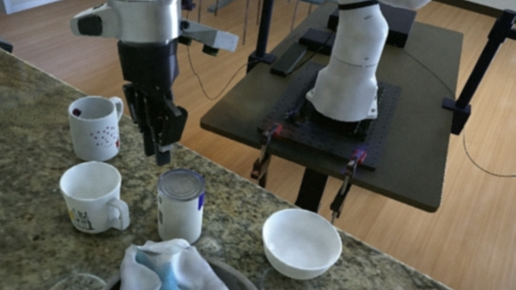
Query: please estimate depth for the white bowl near (306, 244)
A) 72.2 cm B) 149.0 cm C) 307.6 cm
Result: A)
Query: Tell me how wide the white mug near (87, 190) is.
A) 8.5 cm B) 4.1 cm
Result: A)
Query: Before I do anything, I need to know how wide the white bowl near (306, 244) is.
A) 18.6 cm B) 12.6 cm
Result: B)
Query: What is the longest measurement of the white mug near (87, 190)?
A) 12.0 cm B) 2.9 cm C) 5.9 cm D) 24.3 cm
Result: A)
Query: Give me the depth of the white mug near (87, 190).
A) 74.3 cm B) 43.6 cm
Result: A)
